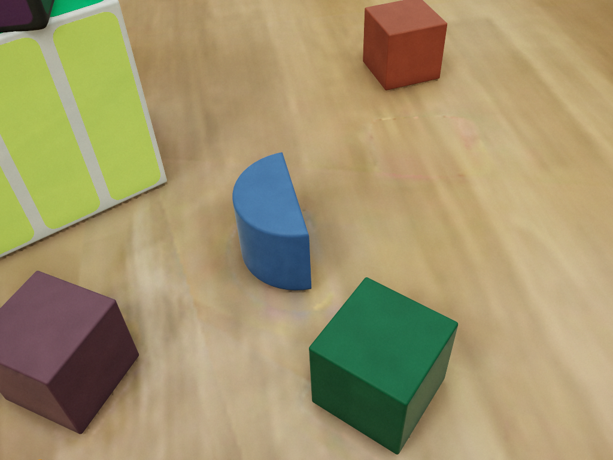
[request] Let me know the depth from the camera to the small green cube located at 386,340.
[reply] Roughly 13.8 centimetres from the viewpoint.
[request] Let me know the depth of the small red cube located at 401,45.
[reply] Roughly 24.0 centimetres from the viewpoint.
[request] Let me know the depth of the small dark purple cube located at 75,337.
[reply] Roughly 14.2 centimetres from the viewpoint.
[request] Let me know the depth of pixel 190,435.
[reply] Roughly 15.1 centimetres from the viewpoint.
